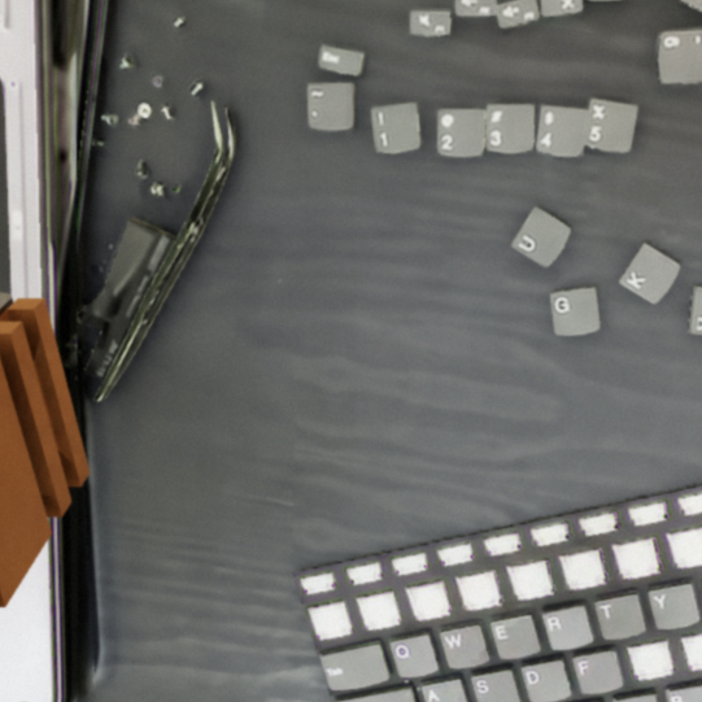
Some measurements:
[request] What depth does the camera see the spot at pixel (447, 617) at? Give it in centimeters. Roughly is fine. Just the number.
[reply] 33
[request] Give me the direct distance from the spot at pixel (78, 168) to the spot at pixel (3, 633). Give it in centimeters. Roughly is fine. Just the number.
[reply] 17
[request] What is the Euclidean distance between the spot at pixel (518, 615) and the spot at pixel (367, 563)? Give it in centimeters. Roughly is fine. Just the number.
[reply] 6
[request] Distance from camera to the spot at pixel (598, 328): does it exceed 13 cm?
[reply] Yes
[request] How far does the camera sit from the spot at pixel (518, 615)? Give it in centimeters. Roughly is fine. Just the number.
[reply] 32
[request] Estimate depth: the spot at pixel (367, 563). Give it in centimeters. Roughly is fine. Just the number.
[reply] 33
